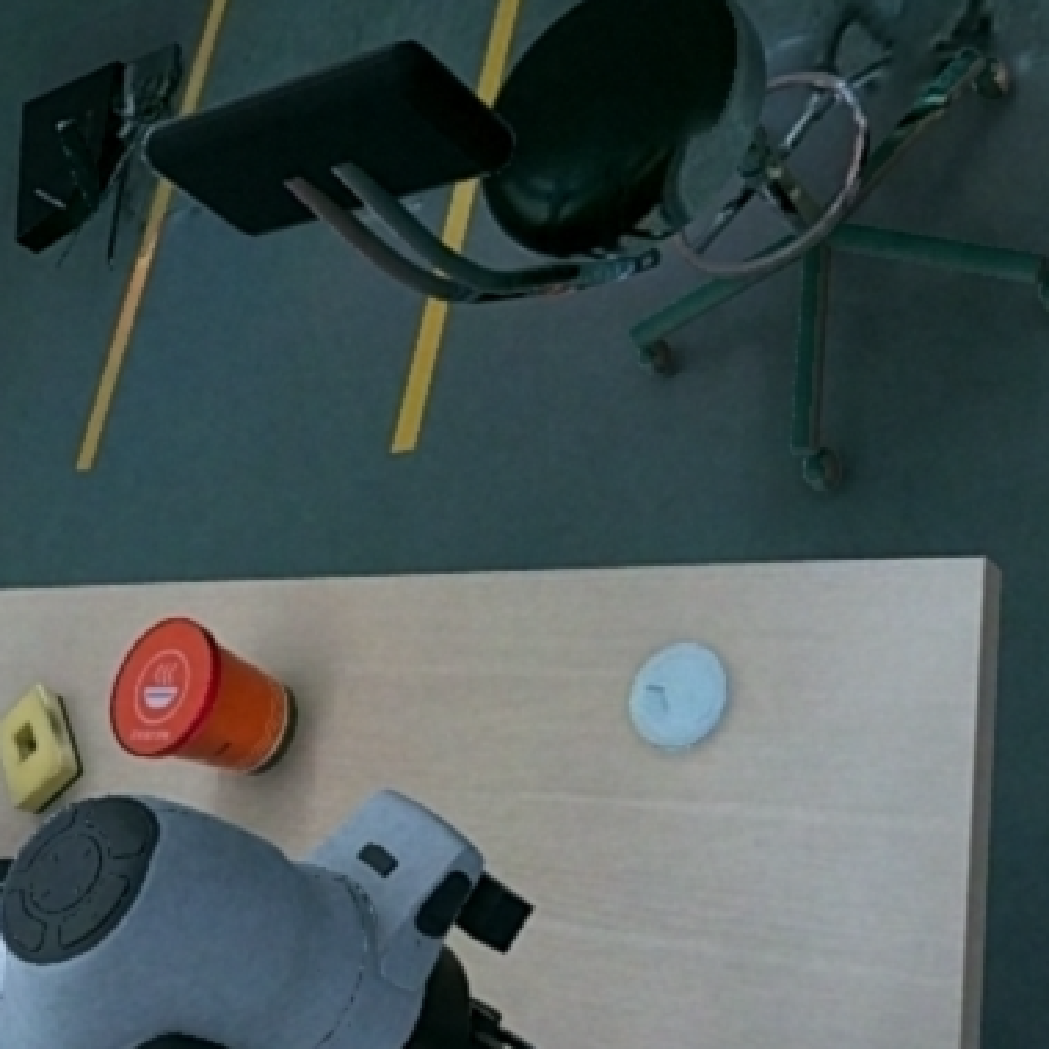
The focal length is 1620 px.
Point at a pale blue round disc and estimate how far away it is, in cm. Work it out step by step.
Location: (685, 680)
Edge pixels: (640, 734), (717, 657)
Size in pixels = sqrt((717 - 640)^2 + (734 - 657)^2) = 109 px
Real size: about 7.3 cm
Distance = focal length * real size / size in pixels = 1620 * 7.3 / 109 = 108.5 cm
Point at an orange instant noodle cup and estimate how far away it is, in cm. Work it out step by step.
Location: (263, 705)
Edge pixels: (222, 769), (264, 671)
Size in pixels = sqrt((264 - 222)^2 + (769 - 671)^2) = 107 px
Real size: about 8.3 cm
Distance = focal length * real size / size in pixels = 1620 * 8.3 / 107 = 125.7 cm
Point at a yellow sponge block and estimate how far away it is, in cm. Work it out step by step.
Location: (42, 766)
Edge pixels: (26, 696), (51, 803)
Size in pixels = sqrt((51 - 26)^2 + (803 - 696)^2) = 110 px
Real size: about 10.4 cm
Distance = focal length * real size / size in pixels = 1620 * 10.4 / 110 = 153.2 cm
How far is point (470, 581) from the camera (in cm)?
122.8
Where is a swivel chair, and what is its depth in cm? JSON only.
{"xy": [661, 103], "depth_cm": 151.6}
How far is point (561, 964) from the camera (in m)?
1.055
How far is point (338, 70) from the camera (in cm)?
119.2
